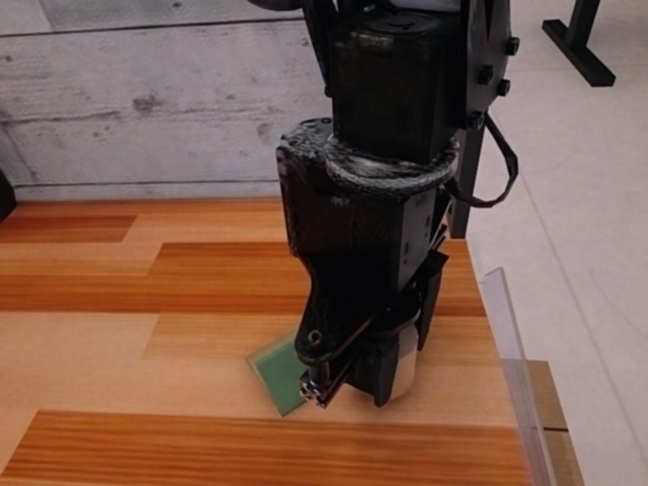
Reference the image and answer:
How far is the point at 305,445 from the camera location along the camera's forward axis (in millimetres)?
195

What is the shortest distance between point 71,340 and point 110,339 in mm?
22

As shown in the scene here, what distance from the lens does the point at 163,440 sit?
202 mm

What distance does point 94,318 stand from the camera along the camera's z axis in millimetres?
258

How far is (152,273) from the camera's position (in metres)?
0.282

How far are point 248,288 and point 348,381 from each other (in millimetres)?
94

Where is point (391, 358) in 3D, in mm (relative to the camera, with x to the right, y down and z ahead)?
(25, 43, 167)

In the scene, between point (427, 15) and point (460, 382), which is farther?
point (460, 382)

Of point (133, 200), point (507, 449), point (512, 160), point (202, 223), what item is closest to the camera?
point (512, 160)

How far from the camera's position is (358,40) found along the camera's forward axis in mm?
111

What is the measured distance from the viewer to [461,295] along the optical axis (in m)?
0.250

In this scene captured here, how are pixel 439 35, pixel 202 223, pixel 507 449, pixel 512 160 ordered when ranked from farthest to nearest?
pixel 202 223
pixel 507 449
pixel 512 160
pixel 439 35

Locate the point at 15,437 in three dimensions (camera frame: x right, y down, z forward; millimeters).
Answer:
(-143, 90, 208)

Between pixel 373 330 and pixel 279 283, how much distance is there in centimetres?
12.6

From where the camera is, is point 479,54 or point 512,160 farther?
point 512,160

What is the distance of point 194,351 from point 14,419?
0.286ft

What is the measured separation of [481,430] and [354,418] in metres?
0.055

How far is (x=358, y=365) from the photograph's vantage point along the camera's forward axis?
0.158 meters

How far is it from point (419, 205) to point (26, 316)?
24.5 cm

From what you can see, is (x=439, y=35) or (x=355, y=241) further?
(x=355, y=241)

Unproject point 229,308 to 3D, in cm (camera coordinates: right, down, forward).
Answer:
(-5.4, 3.7, 25.6)

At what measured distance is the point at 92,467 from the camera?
195 millimetres

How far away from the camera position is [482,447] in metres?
0.189
